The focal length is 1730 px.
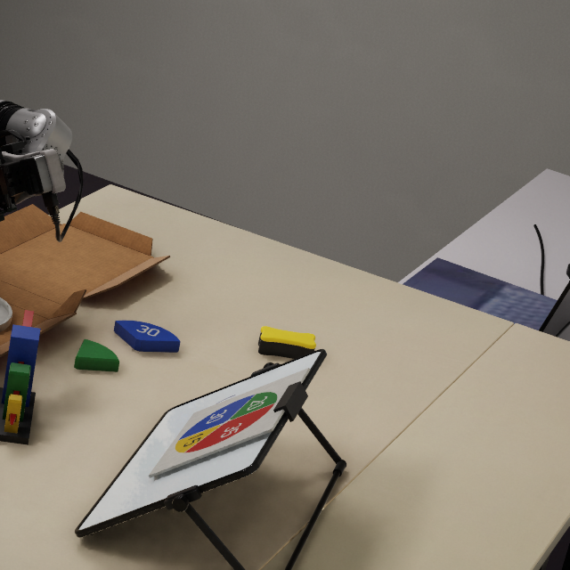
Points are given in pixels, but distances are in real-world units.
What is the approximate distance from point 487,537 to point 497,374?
41.0 cm

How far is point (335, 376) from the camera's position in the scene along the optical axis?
2.11m

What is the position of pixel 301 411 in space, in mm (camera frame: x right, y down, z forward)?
(18, 137, 1888)

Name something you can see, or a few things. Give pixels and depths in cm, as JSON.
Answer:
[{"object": "green slice", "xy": [109, 362], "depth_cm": 200.2}, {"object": "printout", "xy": [240, 427], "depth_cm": 170.1}, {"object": "blue slice", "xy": [137, 338], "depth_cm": 206.4}]

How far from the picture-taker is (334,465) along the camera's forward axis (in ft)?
6.26

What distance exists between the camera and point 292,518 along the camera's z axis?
178.8 cm

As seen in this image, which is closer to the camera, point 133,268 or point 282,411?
point 282,411

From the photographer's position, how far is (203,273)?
2319 mm

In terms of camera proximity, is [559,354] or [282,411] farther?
[559,354]

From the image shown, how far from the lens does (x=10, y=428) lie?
181.9 centimetres

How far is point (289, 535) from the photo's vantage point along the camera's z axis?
1.76 meters

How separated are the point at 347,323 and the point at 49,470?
1.950 feet

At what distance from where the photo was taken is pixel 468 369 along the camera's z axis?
2204 millimetres

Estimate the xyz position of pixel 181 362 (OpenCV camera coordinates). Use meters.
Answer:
(-0.124, 0.093, 2.065)

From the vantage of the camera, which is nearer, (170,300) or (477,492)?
(477,492)

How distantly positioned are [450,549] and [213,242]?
76.5 cm

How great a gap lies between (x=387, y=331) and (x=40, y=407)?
546mm

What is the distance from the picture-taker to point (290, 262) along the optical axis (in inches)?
95.01
